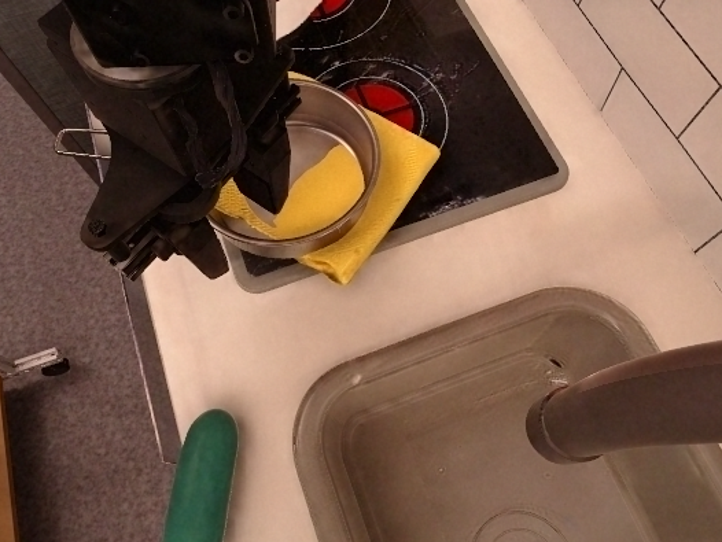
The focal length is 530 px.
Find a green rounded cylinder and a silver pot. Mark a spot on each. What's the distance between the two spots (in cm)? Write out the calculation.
Green rounded cylinder: pixel (201, 456), depth: about 22.5 cm
Silver pot: pixel (331, 110), depth: about 29.0 cm
Difference across the image: about 17.3 cm
Depth difference = 29.0 - 22.5 = 6.5 cm
Distance = sqrt(difference across the image^2 + depth difference^2) = sqrt(17.3^2 + 6.5^2) = 18.5 cm
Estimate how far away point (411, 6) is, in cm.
35.0
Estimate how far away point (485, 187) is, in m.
0.296
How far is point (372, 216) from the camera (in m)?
0.281
